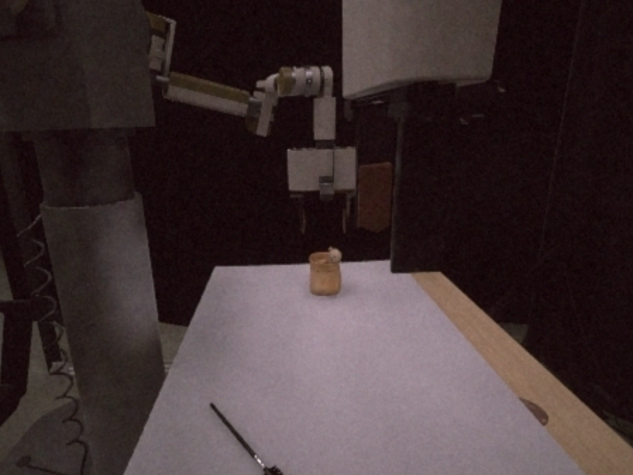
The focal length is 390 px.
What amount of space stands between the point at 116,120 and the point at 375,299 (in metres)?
0.603

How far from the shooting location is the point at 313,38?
1658 millimetres

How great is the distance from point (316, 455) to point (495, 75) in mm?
1828

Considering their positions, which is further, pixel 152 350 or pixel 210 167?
pixel 210 167

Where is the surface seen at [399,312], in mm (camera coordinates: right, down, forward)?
(159, 149, 803)

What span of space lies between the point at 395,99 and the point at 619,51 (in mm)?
1687

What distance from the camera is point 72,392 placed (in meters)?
1.554

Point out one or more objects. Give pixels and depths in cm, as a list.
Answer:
- brown sack shaped holder (324,286): 85.4 cm

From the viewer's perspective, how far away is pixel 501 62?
5.889 feet

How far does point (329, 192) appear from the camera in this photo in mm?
792

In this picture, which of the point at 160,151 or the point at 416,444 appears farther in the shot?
the point at 160,151

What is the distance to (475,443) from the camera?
48.6 centimetres

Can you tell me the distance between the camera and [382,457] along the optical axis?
0.460m

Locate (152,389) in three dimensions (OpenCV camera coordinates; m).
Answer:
(-0.305, 0.281, 0.694)

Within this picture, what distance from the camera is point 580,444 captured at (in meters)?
0.520

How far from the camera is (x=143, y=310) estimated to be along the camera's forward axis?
65.3 cm

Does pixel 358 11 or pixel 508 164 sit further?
pixel 508 164

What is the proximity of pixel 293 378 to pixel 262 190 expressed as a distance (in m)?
1.299
